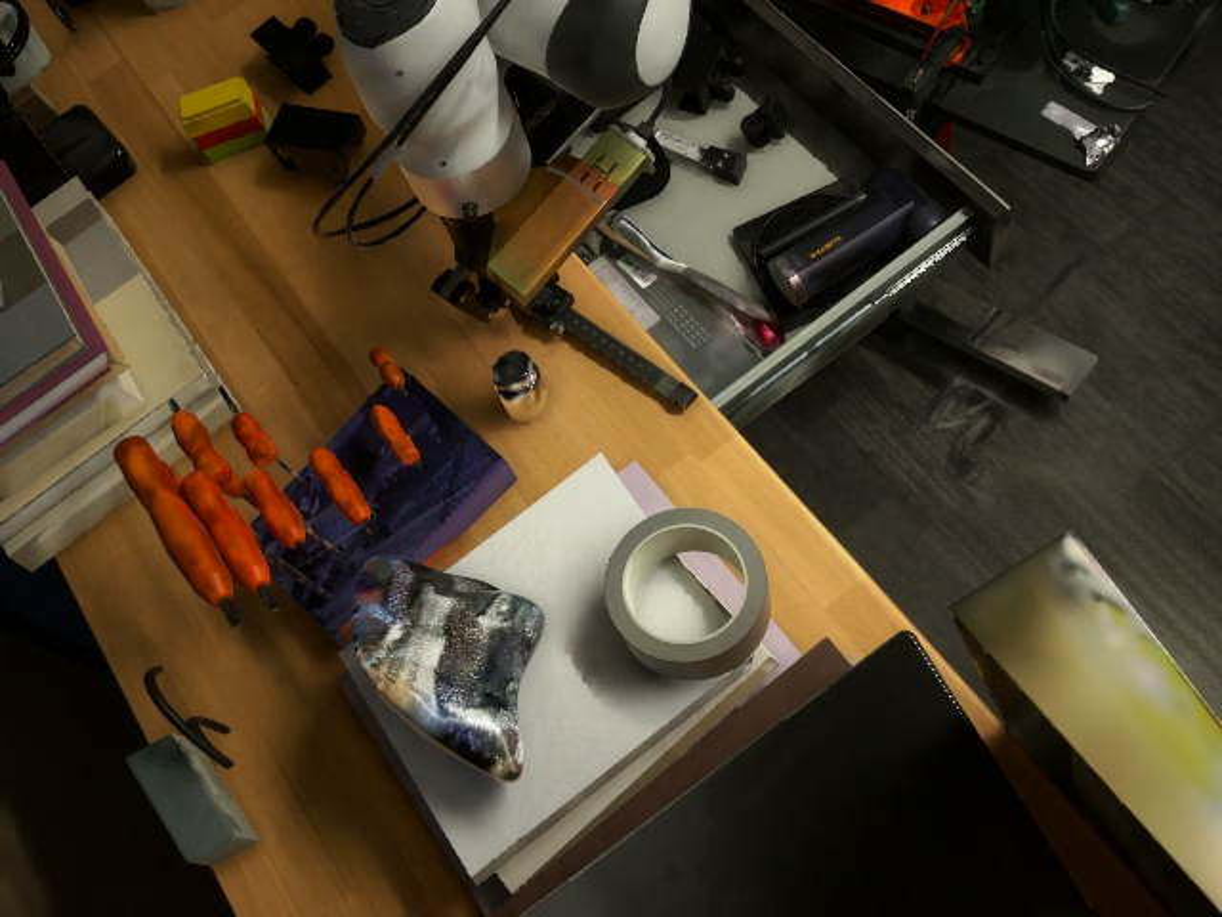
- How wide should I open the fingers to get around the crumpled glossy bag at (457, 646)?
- The crumpled glossy bag at (457, 646) is approximately 4.3 inches in width.
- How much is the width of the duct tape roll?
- The physical width of the duct tape roll comes out to 4.0 inches.
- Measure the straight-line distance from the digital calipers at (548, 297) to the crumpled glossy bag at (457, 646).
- As the crow flies, the digital calipers at (548, 297) to the crumpled glossy bag at (457, 646) is 13.3 inches.
